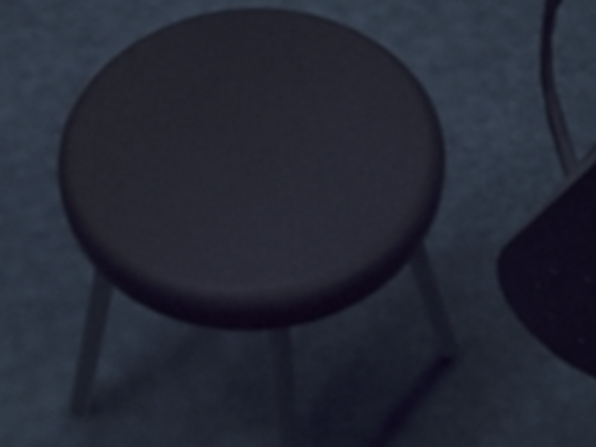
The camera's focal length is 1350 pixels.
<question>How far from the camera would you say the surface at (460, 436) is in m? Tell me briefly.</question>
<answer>About 1.48 m.</answer>
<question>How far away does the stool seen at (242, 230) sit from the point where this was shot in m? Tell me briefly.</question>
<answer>Close to 1.12 m.</answer>
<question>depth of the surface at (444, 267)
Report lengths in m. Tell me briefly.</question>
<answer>Somewhere near 1.61 m.</answer>
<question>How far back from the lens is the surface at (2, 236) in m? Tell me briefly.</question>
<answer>Depth: 1.64 m.</answer>
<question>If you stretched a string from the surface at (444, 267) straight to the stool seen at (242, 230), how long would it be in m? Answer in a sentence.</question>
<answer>That's roughly 0.54 m.</answer>
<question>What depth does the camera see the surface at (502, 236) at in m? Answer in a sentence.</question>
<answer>The depth is 1.64 m.</answer>
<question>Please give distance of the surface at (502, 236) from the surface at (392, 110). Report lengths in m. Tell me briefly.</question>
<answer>roughly 0.49 m</answer>
